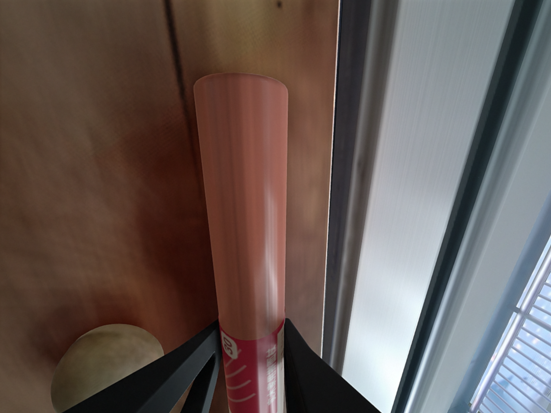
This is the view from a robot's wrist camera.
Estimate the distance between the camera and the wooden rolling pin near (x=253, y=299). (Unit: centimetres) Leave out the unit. 7.2
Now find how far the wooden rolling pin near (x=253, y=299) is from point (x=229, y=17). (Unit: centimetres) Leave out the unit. 11.0
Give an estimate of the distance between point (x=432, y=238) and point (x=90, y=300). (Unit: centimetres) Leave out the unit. 26.2
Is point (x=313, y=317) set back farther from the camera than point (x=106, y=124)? yes
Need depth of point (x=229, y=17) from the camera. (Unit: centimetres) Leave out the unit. 7.6
